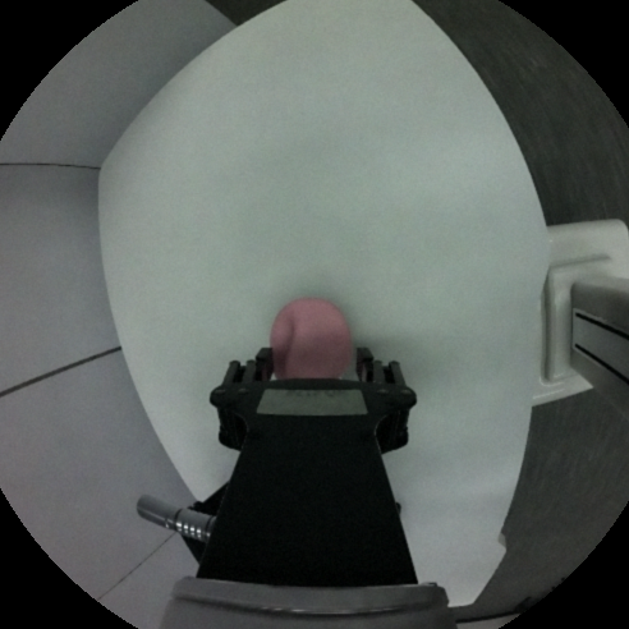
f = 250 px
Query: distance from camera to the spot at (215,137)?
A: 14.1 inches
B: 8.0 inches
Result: B
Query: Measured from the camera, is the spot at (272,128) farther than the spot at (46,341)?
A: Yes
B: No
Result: B
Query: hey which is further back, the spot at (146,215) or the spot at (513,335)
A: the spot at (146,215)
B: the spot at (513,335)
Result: A
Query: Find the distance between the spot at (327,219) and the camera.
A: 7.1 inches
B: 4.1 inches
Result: A
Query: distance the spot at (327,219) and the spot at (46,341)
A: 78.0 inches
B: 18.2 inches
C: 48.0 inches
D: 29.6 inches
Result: B
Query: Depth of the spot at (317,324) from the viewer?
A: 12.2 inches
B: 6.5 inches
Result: B
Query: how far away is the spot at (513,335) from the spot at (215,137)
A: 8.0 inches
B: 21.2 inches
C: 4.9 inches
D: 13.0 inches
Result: D
